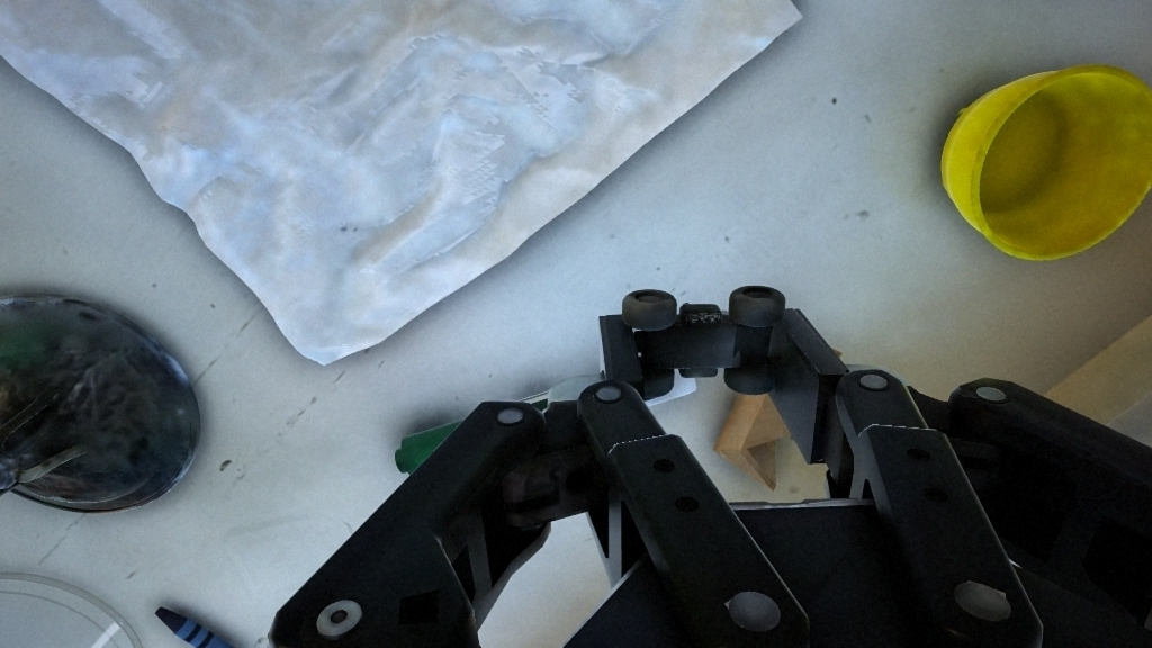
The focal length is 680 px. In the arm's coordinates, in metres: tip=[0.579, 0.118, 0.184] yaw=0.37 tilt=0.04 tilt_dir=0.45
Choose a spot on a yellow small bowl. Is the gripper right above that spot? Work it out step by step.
Yellow small bowl: pixel (1018, 153)
Where the gripper would land: (642, 246)
Gap right in the picture ≈ 0.135 m
Gap up in the picture ≈ 0.028 m
Picture right, in the arm's axes = (cos(yaw), sin(yaw)) = (cos(0.37), sin(0.37)) = (0.932, 0.362)
Picture up, in the arm's axes = (-sin(yaw), cos(yaw)) = (-0.362, 0.932)
Move = gap right * picture right + gap up * picture up = 0.135 * (0.932, 0.362) + 0.028 * (-0.362, 0.932) = (0.116, 0.075) m
New position = tip + move = (0.579, 0.118) + (0.116, 0.075) = (0.695, 0.193) m
Length of the move = sqrt(0.116^2 + 0.075^2) = 0.138 m
Lined up (within 0.02 m)? 0.138 >= 0.02, so no
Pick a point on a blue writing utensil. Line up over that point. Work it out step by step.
Blue writing utensil: pixel (186, 633)
Where the gripper would land: (642, 246)
Gap right in the picture ≈ -0.206 m
Gap up in the picture ≈ -0.164 m
Picture right, in the arm's axes = (cos(yaw), sin(yaw)) = (cos(0.37), sin(0.37)) = (0.932, 0.362)
Picture up, in the arm's axes = (-sin(yaw), cos(yaw)) = (-0.362, 0.932)
Move = gap right * picture right + gap up * picture up = -0.206 * (0.932, 0.362) + (-0.164) * (-0.362, 0.932) = (-0.133, -0.227) m
New position = tip + move = (0.579, 0.118) + (-0.133, -0.227) = (0.446, -0.109) m
Length of the move = sqrt((-0.133)^2 + (-0.227)^2) = 0.263 m
Already lined up (within 0.02 m)? 0.263 >= 0.02, so no
